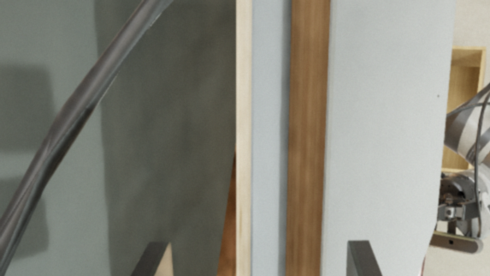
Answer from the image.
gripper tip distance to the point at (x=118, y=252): 6.7 cm
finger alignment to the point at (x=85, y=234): left: 6.2 cm, then up: 0.5 cm
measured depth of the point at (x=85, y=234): 21.3 cm
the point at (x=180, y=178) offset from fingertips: left: 3.8 cm, then up: 0.7 cm, then forward: 8.4 cm
